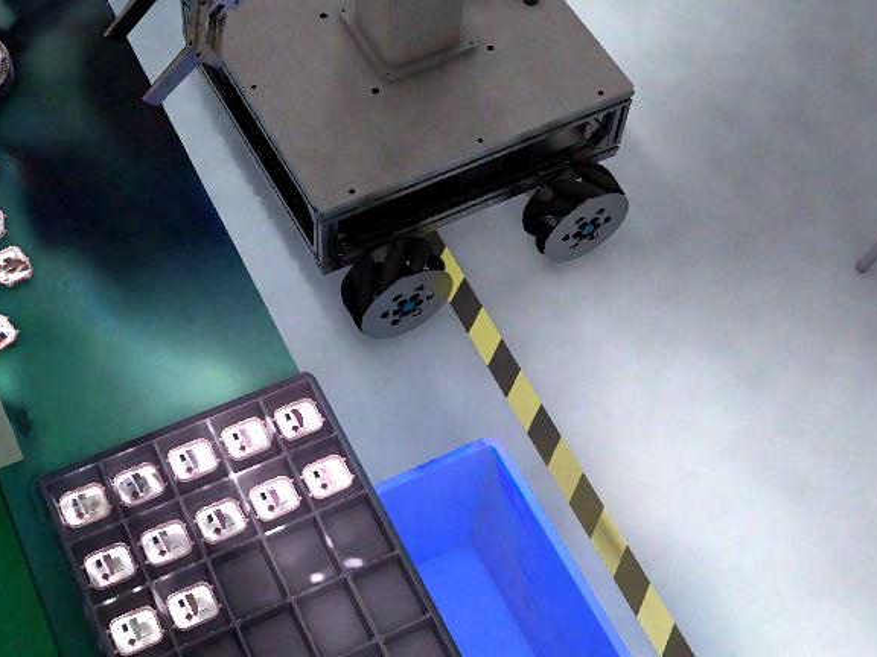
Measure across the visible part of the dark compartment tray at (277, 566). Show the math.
Actual span ≈ 31.1 cm
Opposite edges: (90, 629), (386, 512)
Apparent span = √((386 - 90)² + (629 - 512)²) = 318 px
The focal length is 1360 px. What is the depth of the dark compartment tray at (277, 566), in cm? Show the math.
Depth = focal length · actual span / apparent span = 1360 · 31.1 / 318 = 133.0 cm
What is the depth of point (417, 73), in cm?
224.2
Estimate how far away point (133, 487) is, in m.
1.40
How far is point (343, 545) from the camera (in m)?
1.38
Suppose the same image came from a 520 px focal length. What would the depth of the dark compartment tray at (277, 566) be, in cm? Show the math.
Depth = focal length · actual span / apparent span = 520 · 31.1 / 318 = 50.9 cm
